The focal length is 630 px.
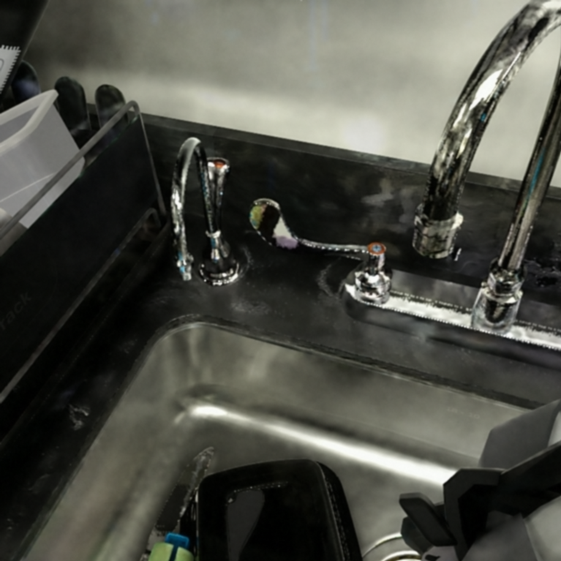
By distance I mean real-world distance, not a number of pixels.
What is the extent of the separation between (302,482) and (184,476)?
12.4 cm

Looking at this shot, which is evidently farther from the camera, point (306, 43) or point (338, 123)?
point (338, 123)

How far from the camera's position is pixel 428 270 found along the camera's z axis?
0.582 metres

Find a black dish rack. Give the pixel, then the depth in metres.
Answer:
[44,277], 0.429 metres

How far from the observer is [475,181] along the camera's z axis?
0.507 m

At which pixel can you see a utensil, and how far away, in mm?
(202, 460), 611 mm

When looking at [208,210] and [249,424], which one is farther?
[249,424]

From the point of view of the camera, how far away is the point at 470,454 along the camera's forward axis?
1.870 feet

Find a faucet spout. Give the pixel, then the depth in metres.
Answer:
(475, 117), 0.272 metres

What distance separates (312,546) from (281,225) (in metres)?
0.258

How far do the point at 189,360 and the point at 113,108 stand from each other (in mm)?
240

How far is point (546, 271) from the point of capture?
1.780 feet

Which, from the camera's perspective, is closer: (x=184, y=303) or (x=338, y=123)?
(x=338, y=123)

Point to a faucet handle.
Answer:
[279, 229]

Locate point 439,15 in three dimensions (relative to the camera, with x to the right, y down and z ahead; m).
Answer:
(0.110, -0.183, 0.437)

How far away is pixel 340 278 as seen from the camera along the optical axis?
22.80 inches

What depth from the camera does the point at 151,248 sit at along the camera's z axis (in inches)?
21.48

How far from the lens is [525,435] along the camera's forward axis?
15.9 cm

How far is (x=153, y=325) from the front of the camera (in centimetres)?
54.8

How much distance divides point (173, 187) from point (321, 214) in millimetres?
194

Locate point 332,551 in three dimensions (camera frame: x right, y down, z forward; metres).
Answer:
(0.041, 0.216, 0.503)
